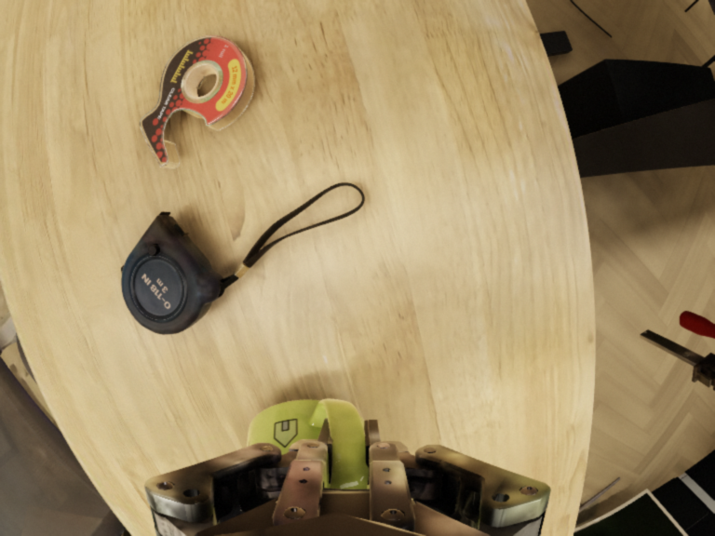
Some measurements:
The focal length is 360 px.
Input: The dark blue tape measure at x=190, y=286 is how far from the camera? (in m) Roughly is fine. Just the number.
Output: 0.19
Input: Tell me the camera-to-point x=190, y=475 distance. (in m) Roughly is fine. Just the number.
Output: 0.10
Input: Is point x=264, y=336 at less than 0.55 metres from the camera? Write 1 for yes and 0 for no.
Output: 1
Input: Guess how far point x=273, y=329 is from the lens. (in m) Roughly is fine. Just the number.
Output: 0.23
